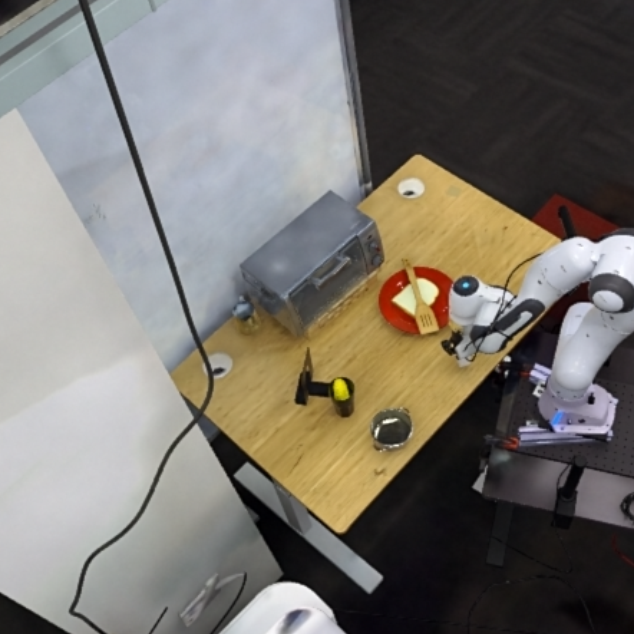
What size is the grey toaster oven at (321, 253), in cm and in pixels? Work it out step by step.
Physical span ≈ 42.1 cm
Edges: (262, 307), (366, 215)
Span in the image = √((366 - 262)² + (307 - 215)²) = 139 px
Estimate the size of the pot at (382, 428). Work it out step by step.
Physical span ≈ 12.2 cm
Edges: (371, 432), (413, 428)
Span in the image = √((413 - 371)² + (432 - 428)²) = 42 px
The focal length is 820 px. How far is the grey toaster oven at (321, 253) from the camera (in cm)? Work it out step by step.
Distance = focal length · physical span / span in the image = 820 · 42.1 / 139 = 248.4 cm
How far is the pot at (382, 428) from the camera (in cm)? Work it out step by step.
Distance = focal length · physical span / span in the image = 820 · 12.2 / 42 = 238.2 cm
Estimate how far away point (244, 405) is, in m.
2.474
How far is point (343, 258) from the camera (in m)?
2.409
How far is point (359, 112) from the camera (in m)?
2.635
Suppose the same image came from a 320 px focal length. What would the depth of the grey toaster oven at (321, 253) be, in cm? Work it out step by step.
Distance = focal length · physical span / span in the image = 320 · 42.1 / 139 = 96.9 cm
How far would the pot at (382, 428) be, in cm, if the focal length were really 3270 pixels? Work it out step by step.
Distance = focal length · physical span / span in the image = 3270 · 12.2 / 42 = 949.9 cm
